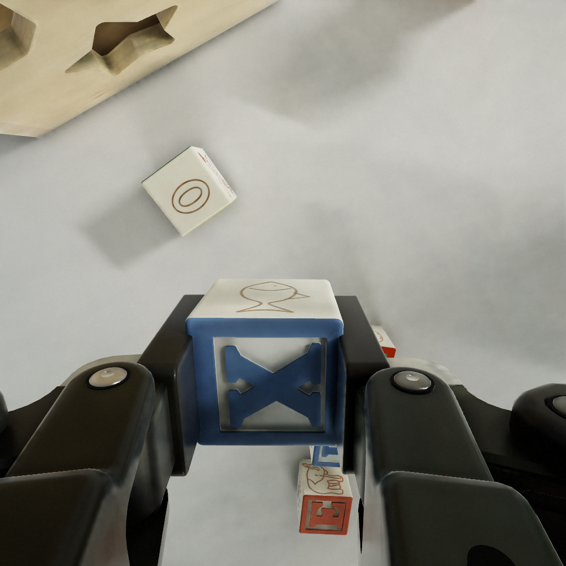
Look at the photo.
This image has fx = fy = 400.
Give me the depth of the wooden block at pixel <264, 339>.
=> 7.6 centimetres
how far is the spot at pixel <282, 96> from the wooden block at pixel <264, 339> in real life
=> 16.2 centimetres
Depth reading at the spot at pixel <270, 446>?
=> 26.2 centimetres
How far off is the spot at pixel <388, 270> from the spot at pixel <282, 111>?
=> 10.3 centimetres
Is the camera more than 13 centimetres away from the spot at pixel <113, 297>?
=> yes
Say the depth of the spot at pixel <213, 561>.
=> 29.0 centimetres
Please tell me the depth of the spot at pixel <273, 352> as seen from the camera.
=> 7.7 centimetres
